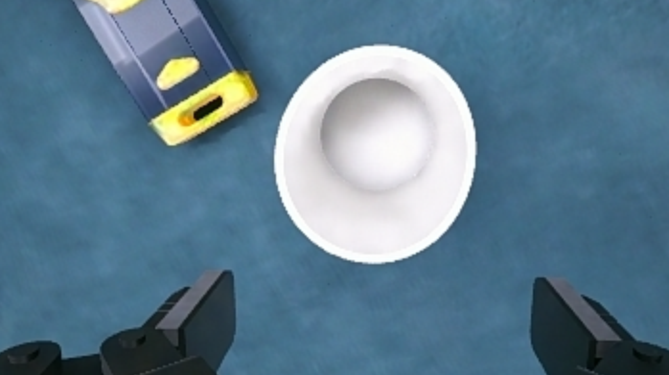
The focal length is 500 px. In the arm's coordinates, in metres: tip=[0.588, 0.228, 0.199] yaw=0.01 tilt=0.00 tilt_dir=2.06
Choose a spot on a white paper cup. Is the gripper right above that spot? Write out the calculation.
White paper cup: pixel (390, 194)
Going straight down, the gripper lands at: (380, 207)
Offset right in the picture: about 0.005 m
Offset up in the picture: about 0.010 m
Picture right, in the arm's axes = (cos(yaw), sin(yaw)) = (cos(0.01), sin(0.01)) = (1.000, 0.010)
Picture up, in the arm's axes = (-sin(yaw), cos(yaw)) = (-0.010, 1.000)
Move = offset right * picture right + offset up * picture up = 0.005 * (1.000, 0.010) + 0.010 * (-0.010, 1.000) = (0.005, 0.010) m
Goal = tip + move = (0.588, 0.228) + (0.005, 0.010) = (0.593, 0.238) m
Distance to move = sqrt(0.005^2 + 0.010^2) = 0.011 m
Lined up (within 0.02 m)? 0.011 < 0.02, so yes
